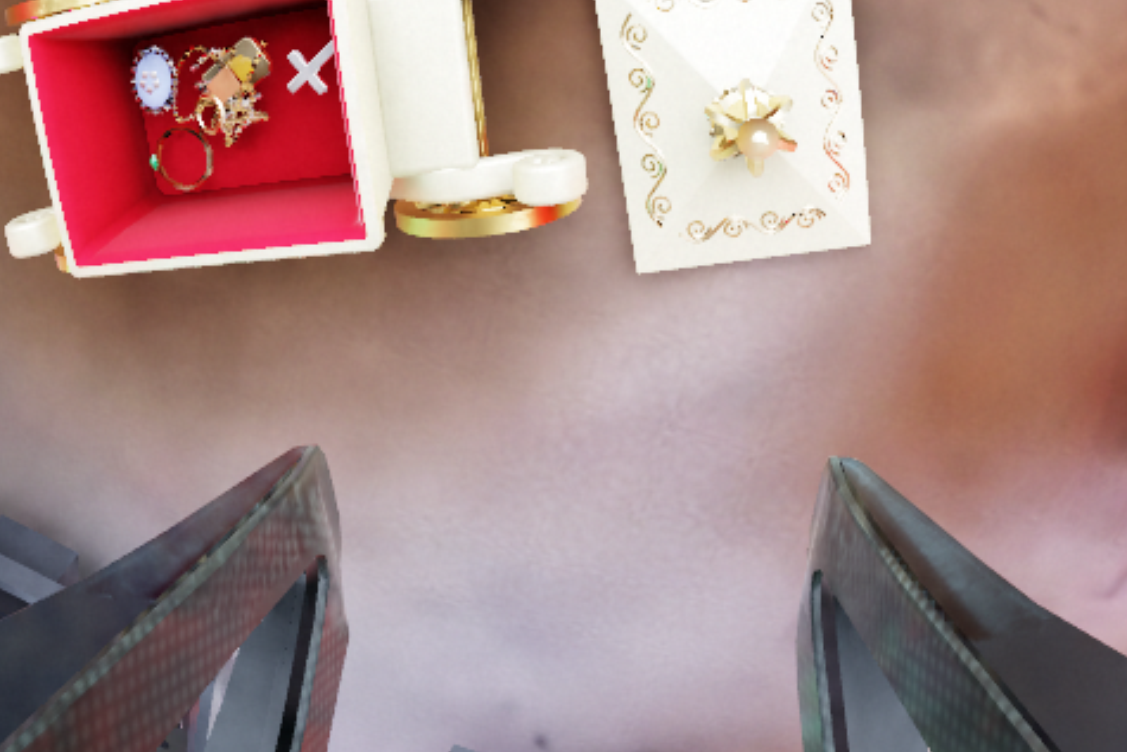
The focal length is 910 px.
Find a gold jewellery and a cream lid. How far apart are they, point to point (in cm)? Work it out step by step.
Gold jewellery: at (226, 79), depth ~ 21.6 cm
Cream lid: at (748, 41), depth ~ 25.0 cm
Offset across the image ~ 14.0 cm
Depth offset = 25.0 - 21.6 = 3.4 cm
Straight-line distance = sqrt(offset across the image**2 + depth offset**2) = sqrt(14.0**2 + 3.4**2) = 14.4 cm
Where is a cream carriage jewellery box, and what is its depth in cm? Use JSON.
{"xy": [361, 131], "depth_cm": 19.5}
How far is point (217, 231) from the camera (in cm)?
21.5
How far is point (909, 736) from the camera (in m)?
0.078
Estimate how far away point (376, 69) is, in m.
0.223
